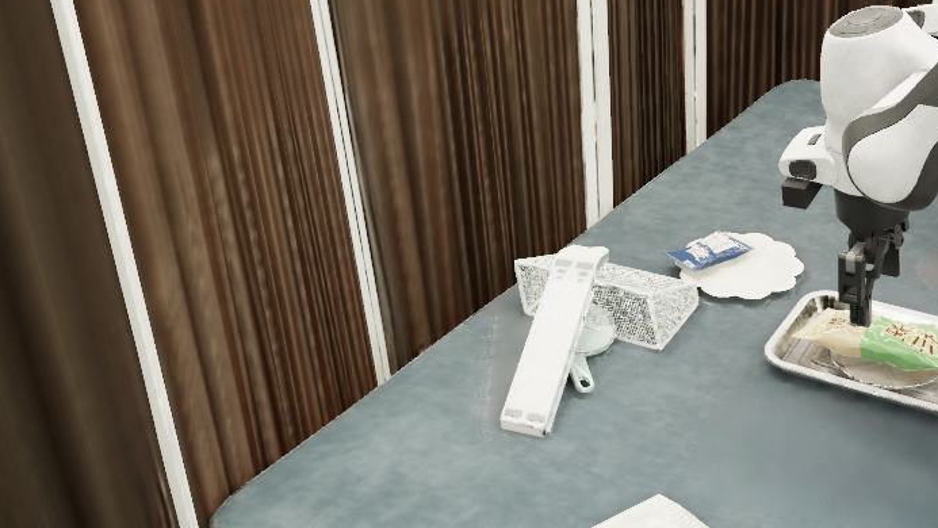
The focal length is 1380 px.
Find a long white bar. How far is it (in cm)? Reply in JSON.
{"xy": [554, 360], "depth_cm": 159.2}
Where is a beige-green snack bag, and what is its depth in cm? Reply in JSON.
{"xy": [915, 356], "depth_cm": 154.2}
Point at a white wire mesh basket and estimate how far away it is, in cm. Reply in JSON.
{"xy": [636, 284], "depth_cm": 168.6}
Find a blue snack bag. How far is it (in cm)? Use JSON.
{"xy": [712, 245], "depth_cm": 181.6}
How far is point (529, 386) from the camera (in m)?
1.575
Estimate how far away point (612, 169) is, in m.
2.114
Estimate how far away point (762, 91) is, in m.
2.583
